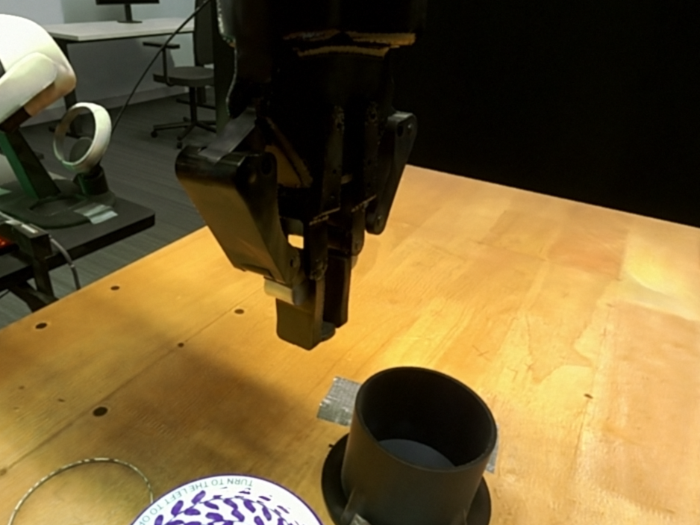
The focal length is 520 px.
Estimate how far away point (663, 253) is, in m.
0.626
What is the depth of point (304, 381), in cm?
40.7
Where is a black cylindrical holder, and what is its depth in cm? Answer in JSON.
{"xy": [419, 443], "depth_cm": 35.3}
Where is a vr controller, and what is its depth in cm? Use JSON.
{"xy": [92, 155], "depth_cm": 66.2}
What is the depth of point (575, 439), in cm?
36.6
